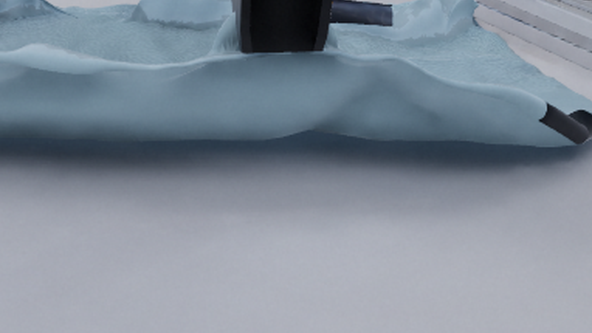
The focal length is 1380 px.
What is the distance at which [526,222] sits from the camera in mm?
390

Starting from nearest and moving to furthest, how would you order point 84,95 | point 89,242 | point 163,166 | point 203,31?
1. point 89,242
2. point 84,95
3. point 163,166
4. point 203,31

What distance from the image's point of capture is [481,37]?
0.56 meters

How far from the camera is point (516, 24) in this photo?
0.59 metres

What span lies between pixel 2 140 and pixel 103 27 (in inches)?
4.67

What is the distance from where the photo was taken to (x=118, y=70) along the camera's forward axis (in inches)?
14.72

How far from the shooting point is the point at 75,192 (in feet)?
1.31

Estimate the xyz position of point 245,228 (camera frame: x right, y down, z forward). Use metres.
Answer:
(-0.014, 0.017, 0.379)

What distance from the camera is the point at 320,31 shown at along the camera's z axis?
0.37 meters

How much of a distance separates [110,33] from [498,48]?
0.15m

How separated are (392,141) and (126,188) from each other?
0.10 m

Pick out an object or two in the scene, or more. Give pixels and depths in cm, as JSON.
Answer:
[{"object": "light blue cloth", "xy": [76, 61], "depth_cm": 37.4}]

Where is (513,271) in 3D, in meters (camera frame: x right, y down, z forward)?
(0.056, 0.027, 0.357)

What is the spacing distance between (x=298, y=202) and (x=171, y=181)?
0.132 feet

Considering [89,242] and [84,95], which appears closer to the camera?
[89,242]

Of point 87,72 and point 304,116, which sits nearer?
point 87,72

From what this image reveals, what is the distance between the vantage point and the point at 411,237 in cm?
37.7

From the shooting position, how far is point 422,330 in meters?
0.32
